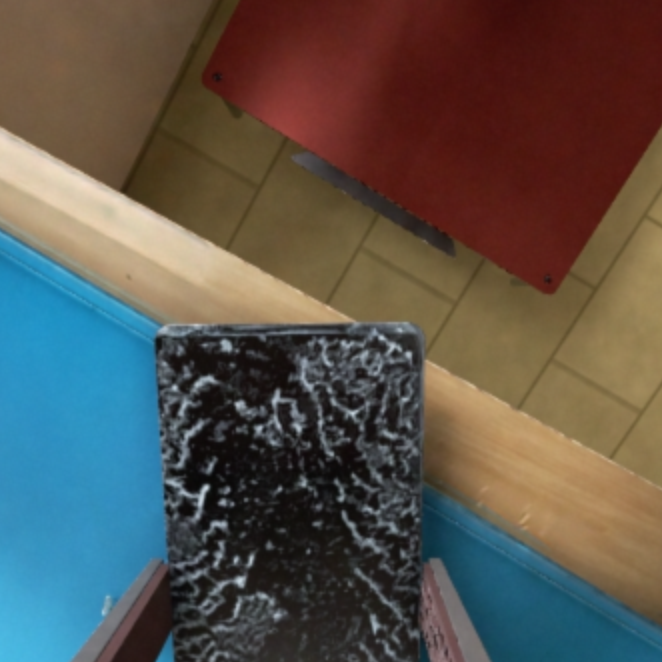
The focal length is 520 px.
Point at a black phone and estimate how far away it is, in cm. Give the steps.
Position in the image: (315, 485)
Opposite edges: (170, 583), (421, 579)
Span in the image = sqrt((421 - 170)^2 + (583 - 579)^2) = 251 px
True span: about 7.2 cm
Distance = focal length * true span / span in the image = 520 * 7.2 / 251 = 14.9 cm
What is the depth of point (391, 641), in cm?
15.3
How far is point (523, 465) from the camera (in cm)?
17.1
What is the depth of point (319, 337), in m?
0.14
